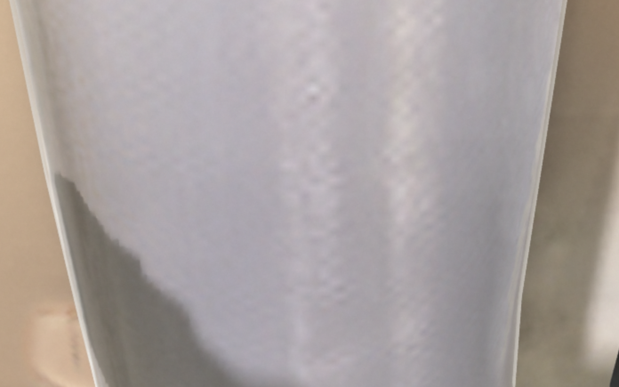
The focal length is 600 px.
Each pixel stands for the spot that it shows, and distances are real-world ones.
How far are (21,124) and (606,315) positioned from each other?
154 millimetres

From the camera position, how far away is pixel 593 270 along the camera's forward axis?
154mm

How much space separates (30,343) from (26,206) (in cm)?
4.0

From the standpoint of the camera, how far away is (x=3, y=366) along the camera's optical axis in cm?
16.3

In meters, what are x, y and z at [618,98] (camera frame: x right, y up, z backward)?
(0.071, 0.022, -0.138)

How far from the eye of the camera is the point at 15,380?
16.5 centimetres

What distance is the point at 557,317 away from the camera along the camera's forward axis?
159 millimetres

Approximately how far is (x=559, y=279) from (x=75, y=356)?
130 mm

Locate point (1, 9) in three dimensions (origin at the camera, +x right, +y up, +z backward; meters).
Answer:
(-0.066, 0.040, -0.130)

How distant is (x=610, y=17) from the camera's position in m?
0.132

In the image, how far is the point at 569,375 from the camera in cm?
16.6

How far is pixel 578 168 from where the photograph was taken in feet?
0.472

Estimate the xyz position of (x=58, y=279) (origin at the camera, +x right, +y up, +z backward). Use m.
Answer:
(-0.065, -0.022, -0.153)

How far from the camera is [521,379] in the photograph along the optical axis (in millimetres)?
166

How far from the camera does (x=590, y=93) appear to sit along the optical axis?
0.451ft
